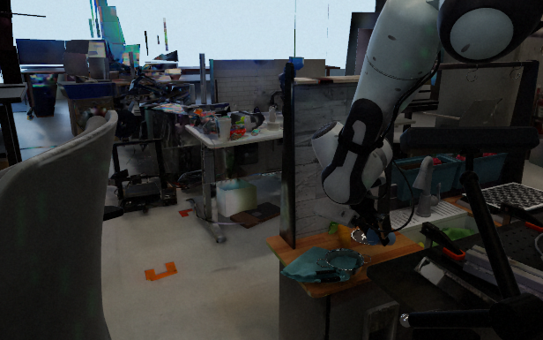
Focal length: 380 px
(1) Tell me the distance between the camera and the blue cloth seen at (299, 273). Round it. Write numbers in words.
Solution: Ninety-three centimetres.
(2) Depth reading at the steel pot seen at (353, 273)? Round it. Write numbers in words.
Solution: Ninety-two centimetres.
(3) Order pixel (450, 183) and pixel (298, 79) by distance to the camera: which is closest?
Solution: Pixel (298, 79).
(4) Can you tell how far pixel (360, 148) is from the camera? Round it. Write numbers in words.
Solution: Sixty-five centimetres.
